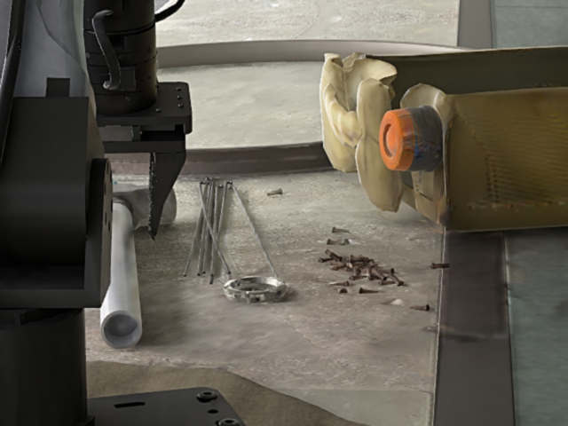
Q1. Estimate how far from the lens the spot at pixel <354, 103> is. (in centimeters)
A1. 138.5cm

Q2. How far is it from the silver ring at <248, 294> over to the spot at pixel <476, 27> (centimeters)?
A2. 115.1cm

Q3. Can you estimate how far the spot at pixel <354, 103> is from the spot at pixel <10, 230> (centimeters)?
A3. 62.3cm

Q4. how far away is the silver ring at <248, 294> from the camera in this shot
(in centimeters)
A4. 112.0cm

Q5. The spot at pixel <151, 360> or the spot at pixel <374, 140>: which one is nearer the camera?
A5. the spot at pixel <151, 360>

